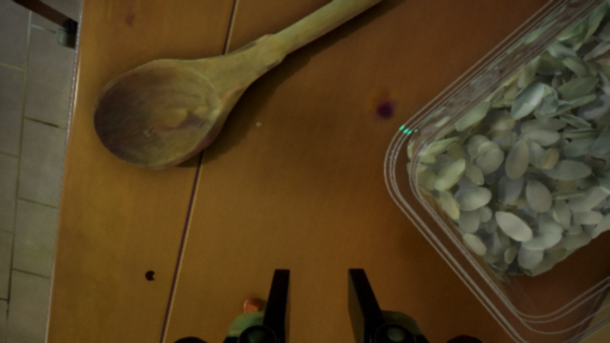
Input: Can you see whether the point at x=440, y=288 or the wooden spoon located at x=152, y=110 is farther from the camera?
Output: point at x=440, y=288
Input: Can you see whether the point at x=170, y=317 or the point at x=537, y=259 is farther from the camera?
Output: point at x=170, y=317
Input: Can you see whether the point at x=441, y=156 or the point at x=375, y=131 is farther from the camera?
Output: point at x=375, y=131
Input: Tell me the distance between the camera and the point at x=607, y=219. Use millimeters.
Output: 151
Input: what is distance of the point at x=518, y=10 to the camera
Use millimeters.
Output: 170
